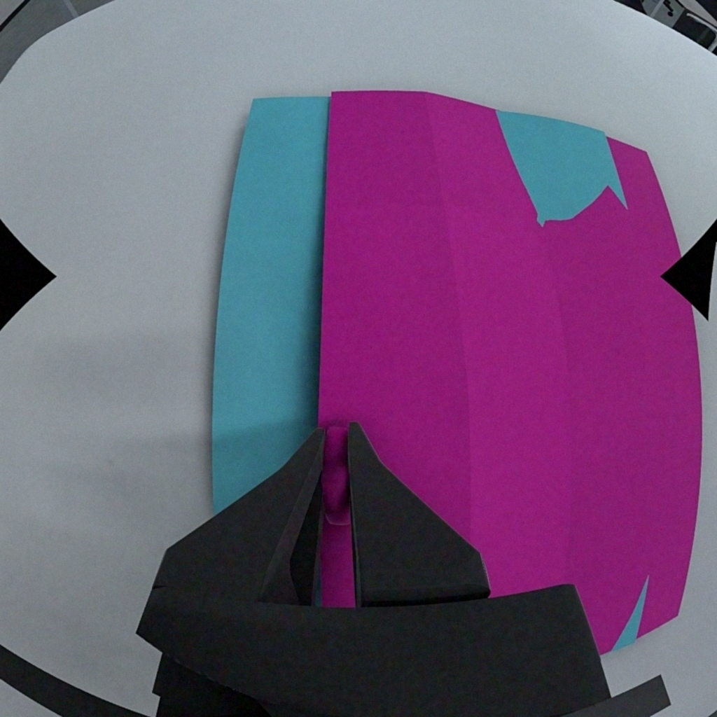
Q: What's the distance to the spot at (74, 270) from the camera position? Answer in a sentence.
A: That's 16.3 cm.
Q: The spot at (246, 185) nearer to the lens than the spot at (218, 47)?
A: yes
Q: Identify the one closer to the camera: the spot at (398, 403) or the spot at (304, 310). Answer in a sentence.
A: The nearer one is the spot at (398, 403).
Q: What is the true 3D distance from the spot at (458, 365) to the spot at (218, 47)? Answer in a sentence.
A: They're about 28.0 cm apart.
Q: From this vantage point, how far off is the spot at (458, 365)? Tell me briefly.
A: Looks like 13.2 cm.
Q: Give me the range from the camera to the spot at (70, 470). Tell me briefly.
A: Around 14.5 cm.
Q: The spot at (398, 403) to the spot at (246, 185), how far? Tell me briefly.
A: Somewhere around 12.1 cm.
